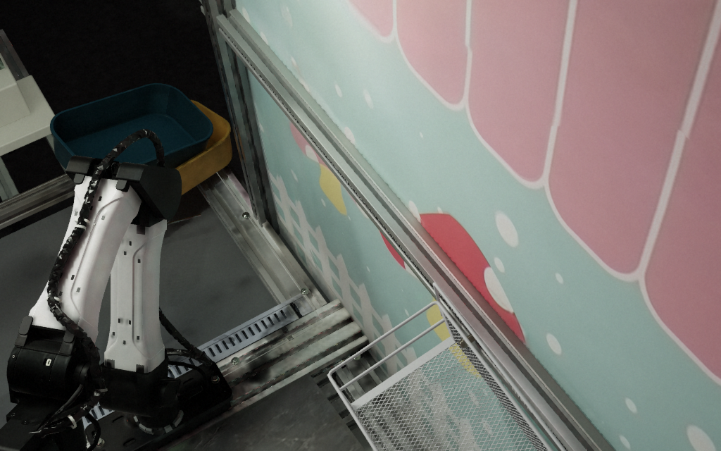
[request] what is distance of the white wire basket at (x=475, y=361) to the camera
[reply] 89.8 centimetres.
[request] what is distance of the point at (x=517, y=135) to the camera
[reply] 70.6 centimetres.
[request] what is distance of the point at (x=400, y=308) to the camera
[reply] 115.0 centimetres.
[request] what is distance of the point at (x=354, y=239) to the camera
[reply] 119.4 centimetres.
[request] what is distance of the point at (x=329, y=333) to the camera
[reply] 139.2 centimetres.
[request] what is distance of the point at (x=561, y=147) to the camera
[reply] 65.9 centimetres.
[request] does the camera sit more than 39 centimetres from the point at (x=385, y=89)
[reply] Yes.
